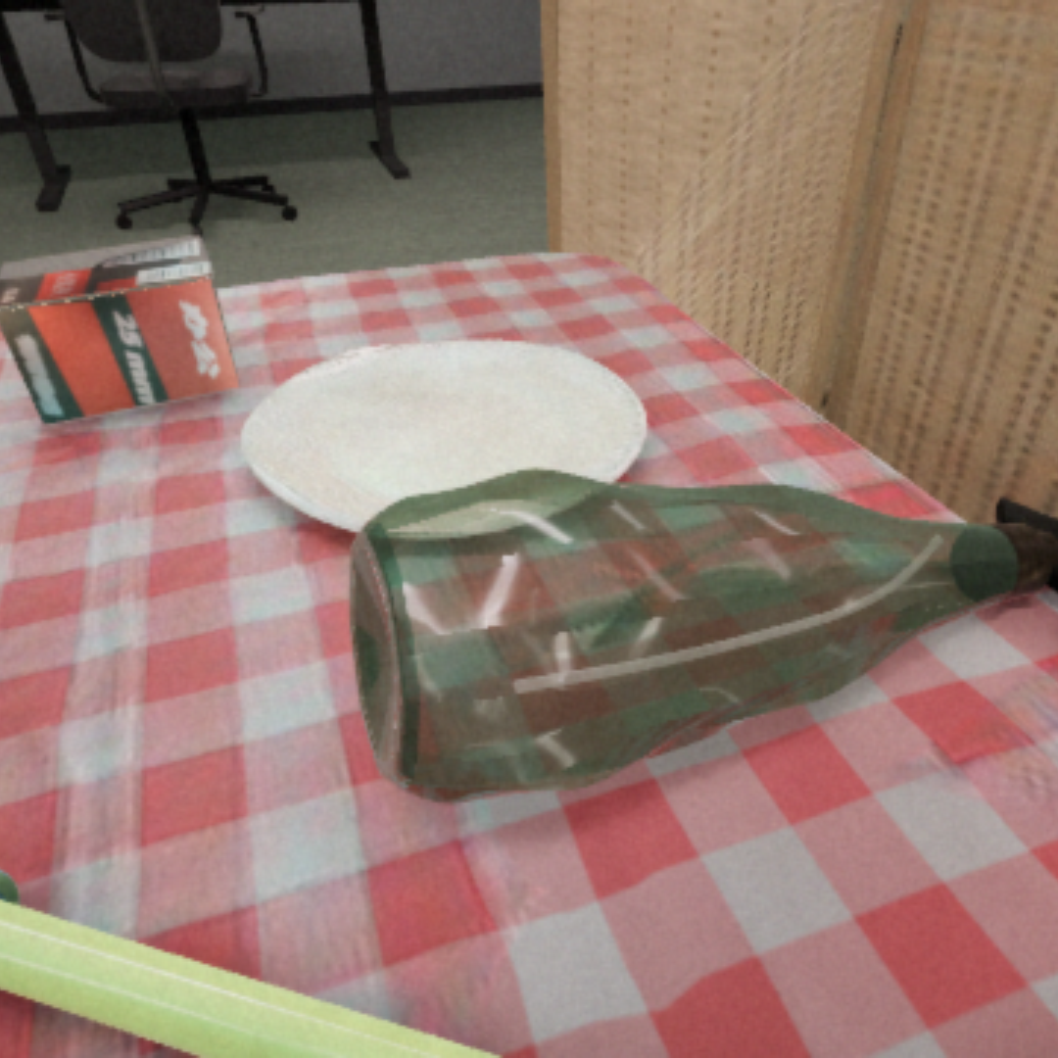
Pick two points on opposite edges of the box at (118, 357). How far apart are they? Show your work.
Real size: about 6.4 cm
Edges: (107, 294), (129, 411)
Size in pixels = sqrt((129 - 107)^2 + (411 - 294)^2) = 119 px
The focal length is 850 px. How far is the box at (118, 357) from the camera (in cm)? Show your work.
Depth = focal length * real size / size in pixels = 850 * 6.4 / 119 = 45.7 cm
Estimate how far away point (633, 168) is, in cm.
108.9
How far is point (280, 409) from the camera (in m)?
0.452
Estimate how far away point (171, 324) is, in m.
0.456
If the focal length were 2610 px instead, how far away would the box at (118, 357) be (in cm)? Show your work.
Depth = focal length * real size / size in pixels = 2610 * 6.4 / 119 = 140.4 cm
